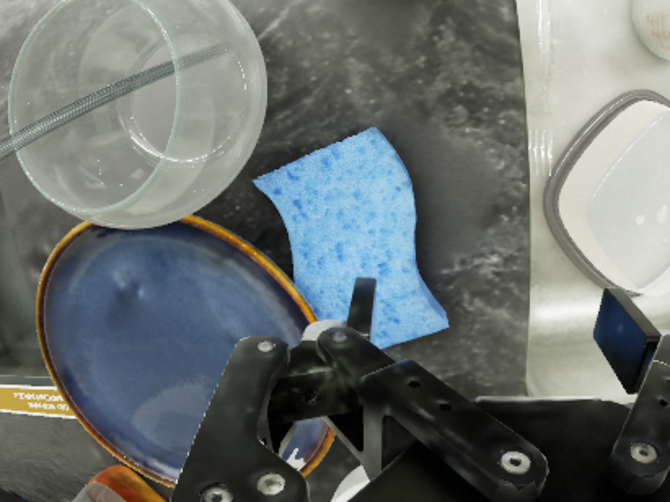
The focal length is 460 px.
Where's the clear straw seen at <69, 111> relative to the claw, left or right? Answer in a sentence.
From the hand's current position, the clear straw seen at <69, 111> is to the left.
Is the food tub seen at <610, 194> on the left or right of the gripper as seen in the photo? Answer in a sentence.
Relative to the end effector, the food tub seen at <610, 194> falls on the right.
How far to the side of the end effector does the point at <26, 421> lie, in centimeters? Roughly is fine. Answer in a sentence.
Lining my fingers up with the point at <26, 421> takes a sideways move of 39 cm to the left.
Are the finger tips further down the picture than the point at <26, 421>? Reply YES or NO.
NO.
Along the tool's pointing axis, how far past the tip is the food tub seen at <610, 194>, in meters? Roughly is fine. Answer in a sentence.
Ignoring sideways offset, the food tub seen at <610, 194> is ahead of the fingertips along the gripper's pointing direction by 0.18 m.
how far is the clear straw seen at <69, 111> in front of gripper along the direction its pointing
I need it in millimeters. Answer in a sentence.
The along-axis distance from the fingertips to the clear straw seen at <69, 111> works out to 8 mm.
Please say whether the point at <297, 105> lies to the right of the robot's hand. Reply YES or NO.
NO
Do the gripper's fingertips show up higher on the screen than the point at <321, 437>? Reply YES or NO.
YES.
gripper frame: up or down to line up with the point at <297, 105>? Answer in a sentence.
In the gripper frame, the vertical direction toward the point at <297, 105> is up.
